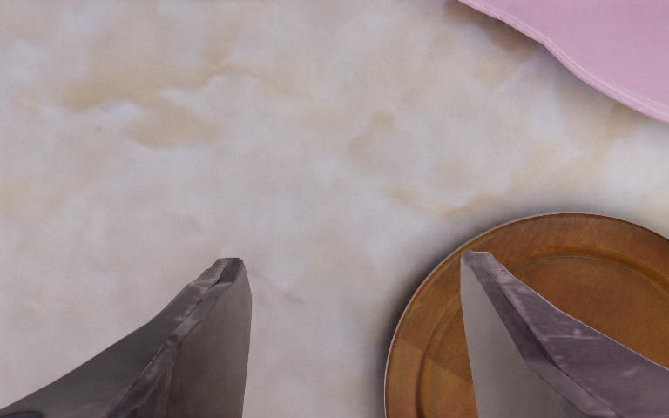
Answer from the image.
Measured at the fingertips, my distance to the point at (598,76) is 102 millimetres.
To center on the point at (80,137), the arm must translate left.
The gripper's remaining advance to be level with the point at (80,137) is 82 millimetres.
